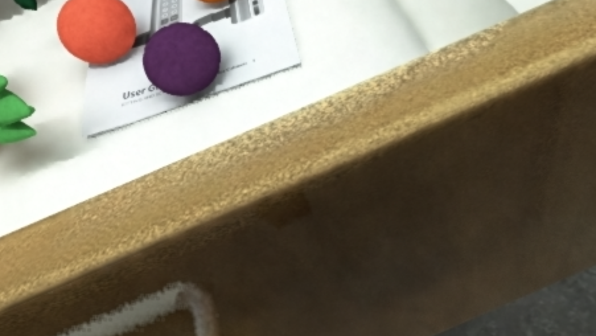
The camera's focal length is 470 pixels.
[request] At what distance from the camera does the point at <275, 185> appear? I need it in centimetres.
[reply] 9.6 cm
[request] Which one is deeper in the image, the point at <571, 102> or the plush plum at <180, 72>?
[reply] the plush plum at <180, 72>
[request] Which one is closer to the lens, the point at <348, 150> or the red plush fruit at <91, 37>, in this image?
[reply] the point at <348, 150>
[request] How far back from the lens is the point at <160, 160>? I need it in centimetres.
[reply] 28.7 cm
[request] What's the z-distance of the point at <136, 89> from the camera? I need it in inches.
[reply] 12.8 in
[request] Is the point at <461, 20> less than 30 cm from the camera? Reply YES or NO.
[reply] YES
